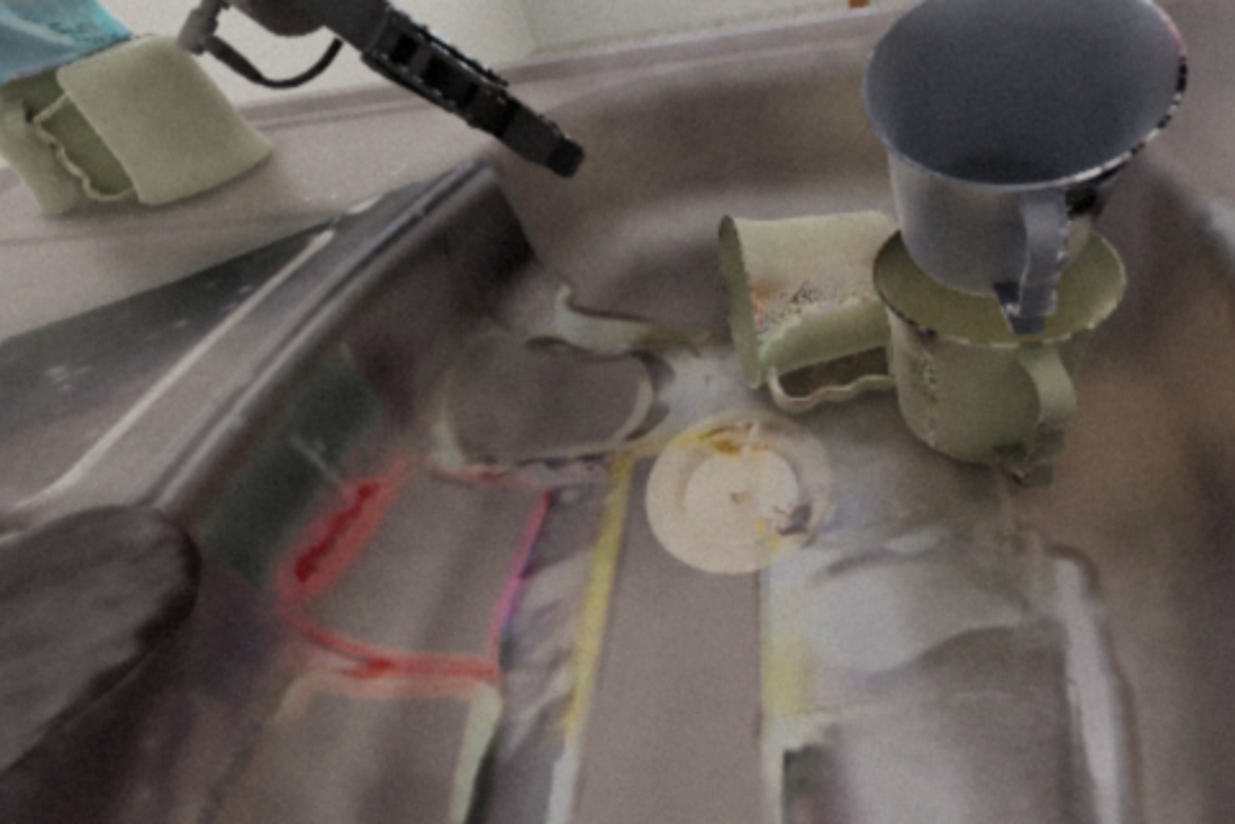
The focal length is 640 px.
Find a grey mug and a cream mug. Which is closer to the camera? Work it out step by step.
Grey mug: pixel (989, 132), depth: about 26.1 cm
Cream mug: pixel (789, 324), depth: about 29.1 cm
Comparison: 26.1 < 29.1
Closer: grey mug
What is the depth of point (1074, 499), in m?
0.255
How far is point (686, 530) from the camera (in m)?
0.284
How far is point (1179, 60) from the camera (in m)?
0.179
